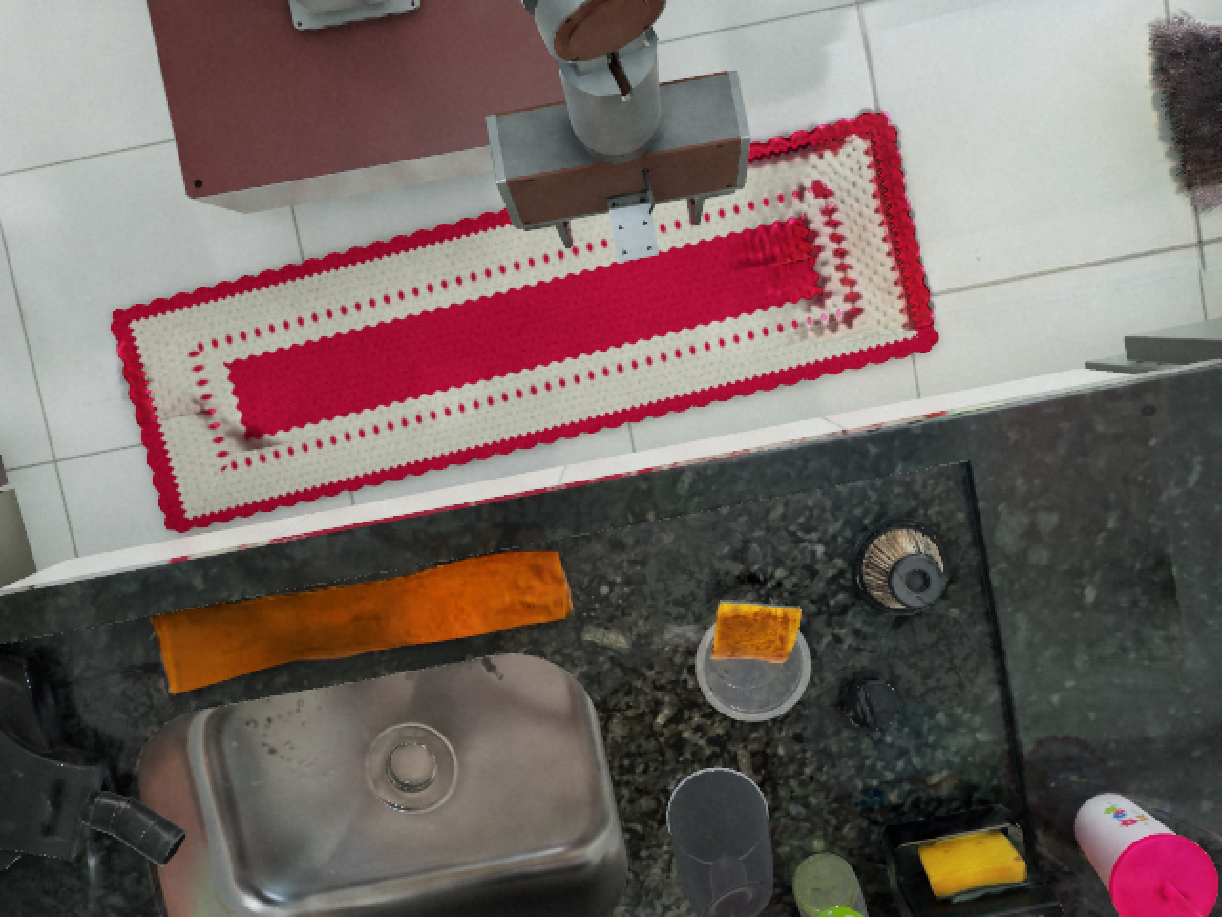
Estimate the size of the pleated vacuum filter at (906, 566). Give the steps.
Actual span: about 9.4 cm
Endpoints: (851, 566), (950, 566)
Apparent span = 950 - 851 = 99 px
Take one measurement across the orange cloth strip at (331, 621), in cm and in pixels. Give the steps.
Actual span: about 40.4 cm
Endpoints: (162, 654), (564, 577)
Apparent span = sqrt((564 - 162)^2 + (654 - 577)^2) = 409 px
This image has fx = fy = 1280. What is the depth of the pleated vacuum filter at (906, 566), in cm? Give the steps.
Depth = focal length * actual span / apparent span = 1280 * 9.4 / 99 = 121.5 cm
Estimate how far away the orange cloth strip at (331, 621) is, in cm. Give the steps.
Depth = focal length * actual span / apparent span = 1280 * 40.4 / 409 = 126.4 cm
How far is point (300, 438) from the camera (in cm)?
217.2
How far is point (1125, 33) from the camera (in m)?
2.088
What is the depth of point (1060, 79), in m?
2.097
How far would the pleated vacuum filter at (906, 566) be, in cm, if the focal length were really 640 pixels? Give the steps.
Depth = focal length * actual span / apparent span = 640 * 9.4 / 99 = 60.8 cm
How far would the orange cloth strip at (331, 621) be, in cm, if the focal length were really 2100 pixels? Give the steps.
Depth = focal length * actual span / apparent span = 2100 * 40.4 / 409 = 207.4 cm
